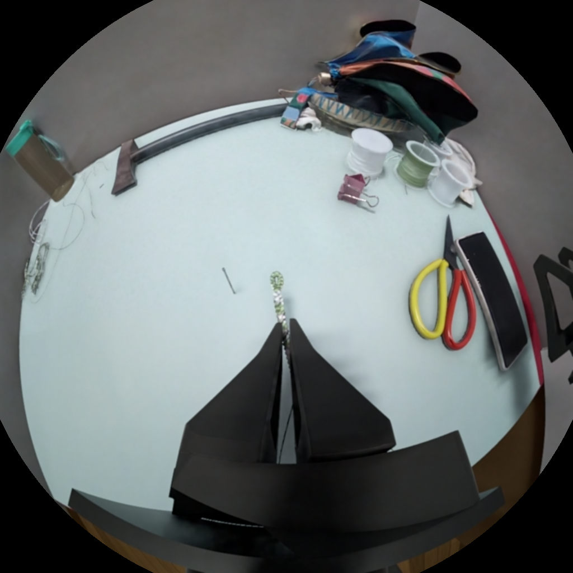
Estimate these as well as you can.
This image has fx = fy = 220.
In camera coordinates, point (452, 244) has a depth of 8 in.
In camera coordinates, the hammer seen at (130, 158) has a depth of 9 in.
In camera coordinates, point (311, 181) has a depth of 9 in.
In camera coordinates, the black phone seen at (486, 260) has a depth of 7 in.
In camera coordinates, the crumpled multicolour fabric seen at (428, 95) has a depth of 6 in.
In camera coordinates, point (289, 62) has a depth of 9 in.
